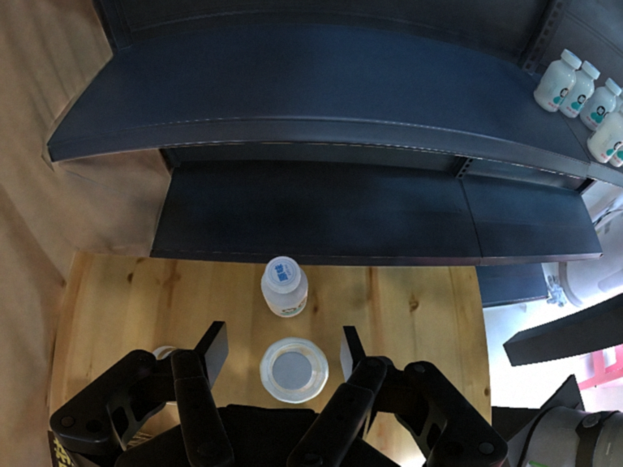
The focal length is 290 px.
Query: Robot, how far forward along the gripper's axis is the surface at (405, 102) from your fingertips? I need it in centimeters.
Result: About 19.6 centimeters.
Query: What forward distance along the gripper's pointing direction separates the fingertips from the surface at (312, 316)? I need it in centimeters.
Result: About 24.2 centimeters.
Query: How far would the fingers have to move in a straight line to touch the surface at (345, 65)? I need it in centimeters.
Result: About 37.3 centimeters.
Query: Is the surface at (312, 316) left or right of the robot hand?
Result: Right.
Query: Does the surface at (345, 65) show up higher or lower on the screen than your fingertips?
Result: Higher.
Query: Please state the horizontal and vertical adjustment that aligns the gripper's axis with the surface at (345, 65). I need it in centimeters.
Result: Right by 6.9 centimeters; up by 27.3 centimeters.
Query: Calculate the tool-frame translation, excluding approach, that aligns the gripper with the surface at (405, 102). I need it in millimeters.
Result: Right by 140 millimeters; up by 202 millimeters.
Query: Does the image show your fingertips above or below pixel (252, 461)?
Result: Above.
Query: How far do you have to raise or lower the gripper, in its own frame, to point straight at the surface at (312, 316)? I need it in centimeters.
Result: Down by 9.8 centimeters.
